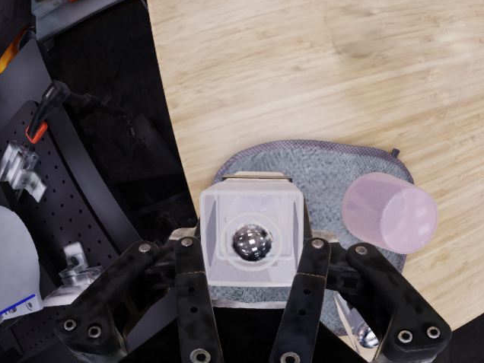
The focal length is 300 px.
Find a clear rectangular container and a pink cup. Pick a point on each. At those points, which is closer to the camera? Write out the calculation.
Clear rectangular container: pixel (264, 240), depth ≈ 11.4 cm
Pink cup: pixel (405, 205), depth ≈ 21.2 cm
Depths: 11.4 < 21.2
Closer to the camera: clear rectangular container
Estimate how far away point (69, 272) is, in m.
0.310
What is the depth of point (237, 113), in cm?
30.3
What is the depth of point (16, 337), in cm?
33.9
